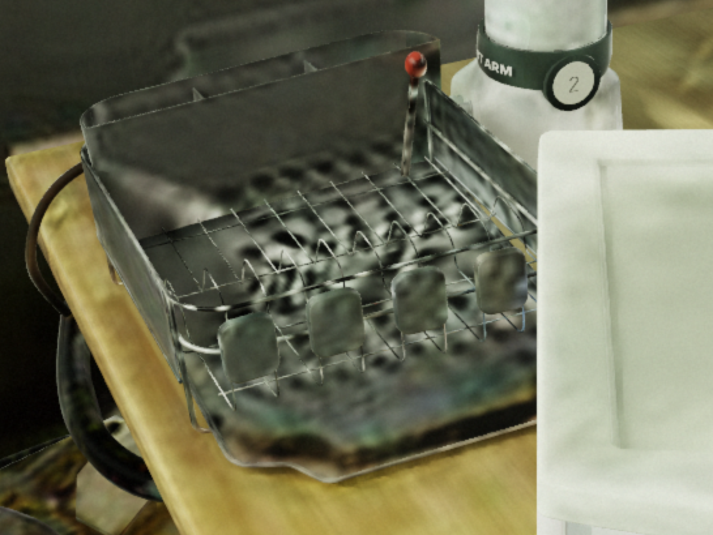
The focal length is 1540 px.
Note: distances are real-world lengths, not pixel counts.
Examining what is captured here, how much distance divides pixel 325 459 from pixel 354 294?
0.13m

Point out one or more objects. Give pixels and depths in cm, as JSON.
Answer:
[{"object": "dark gray dish rack", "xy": [366, 291], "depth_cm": 125.7}]

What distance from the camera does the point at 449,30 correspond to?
1.75 metres

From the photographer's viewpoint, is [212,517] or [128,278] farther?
[128,278]

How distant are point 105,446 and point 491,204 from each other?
1.292 feet

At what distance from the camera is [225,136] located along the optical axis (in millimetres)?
1308

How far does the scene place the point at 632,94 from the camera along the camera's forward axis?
5.265 feet

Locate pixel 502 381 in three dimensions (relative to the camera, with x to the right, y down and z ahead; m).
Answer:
(0.110, 0.086, 1.161)

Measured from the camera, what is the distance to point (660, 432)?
2.039ft

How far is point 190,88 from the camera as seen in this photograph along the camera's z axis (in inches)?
52.41

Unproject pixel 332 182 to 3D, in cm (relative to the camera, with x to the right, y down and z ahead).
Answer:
(-2.2, -7.6, 137.1)

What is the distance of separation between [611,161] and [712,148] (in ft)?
0.18

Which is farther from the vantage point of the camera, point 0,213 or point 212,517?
point 0,213

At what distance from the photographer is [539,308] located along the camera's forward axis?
0.70m

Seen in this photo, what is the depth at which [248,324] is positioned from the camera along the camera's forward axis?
1031mm

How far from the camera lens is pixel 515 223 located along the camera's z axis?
126.5 centimetres

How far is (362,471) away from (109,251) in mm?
336

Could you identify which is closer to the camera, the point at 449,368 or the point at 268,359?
the point at 268,359
